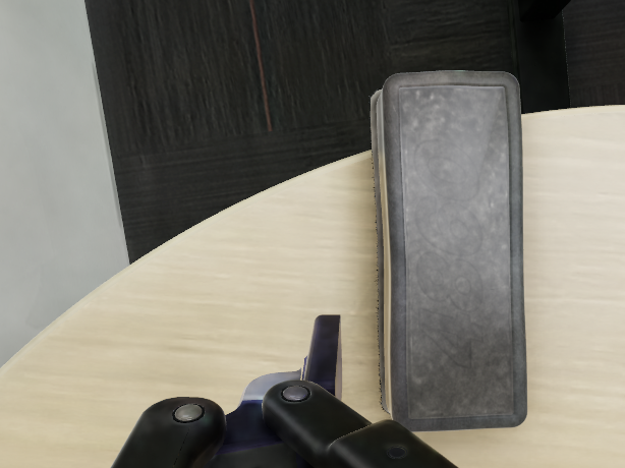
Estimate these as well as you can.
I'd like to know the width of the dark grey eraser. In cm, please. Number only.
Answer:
5.6
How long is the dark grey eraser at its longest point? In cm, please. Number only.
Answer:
12.4
